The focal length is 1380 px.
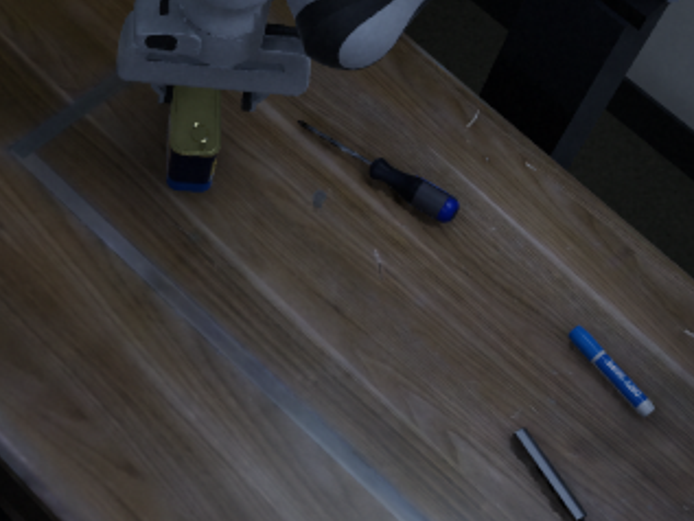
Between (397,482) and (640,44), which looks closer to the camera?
(397,482)

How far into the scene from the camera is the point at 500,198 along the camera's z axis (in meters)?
1.639

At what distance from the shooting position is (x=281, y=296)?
1516mm

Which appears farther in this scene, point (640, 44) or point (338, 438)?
point (640, 44)

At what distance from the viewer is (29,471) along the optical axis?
1.359 m

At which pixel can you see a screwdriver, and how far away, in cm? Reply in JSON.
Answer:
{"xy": [438, 200], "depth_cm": 157.9}

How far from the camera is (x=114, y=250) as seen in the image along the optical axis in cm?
150.4

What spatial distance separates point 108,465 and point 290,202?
1.255 ft

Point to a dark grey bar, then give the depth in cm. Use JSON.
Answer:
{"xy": [552, 482], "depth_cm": 145.0}

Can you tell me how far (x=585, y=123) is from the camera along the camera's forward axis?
2.095 metres

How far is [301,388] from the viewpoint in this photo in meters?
1.465

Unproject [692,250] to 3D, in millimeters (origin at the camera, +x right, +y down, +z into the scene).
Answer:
(665, -18, 2746)

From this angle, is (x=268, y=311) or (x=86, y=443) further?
(x=268, y=311)

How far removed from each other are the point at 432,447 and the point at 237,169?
0.392 m

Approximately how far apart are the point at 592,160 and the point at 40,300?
1597mm

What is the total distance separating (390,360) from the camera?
1504mm

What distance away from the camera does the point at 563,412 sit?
1513 mm

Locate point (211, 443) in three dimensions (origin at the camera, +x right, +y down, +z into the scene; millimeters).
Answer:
(-140, 189, 1414)

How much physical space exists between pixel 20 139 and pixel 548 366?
2.114ft
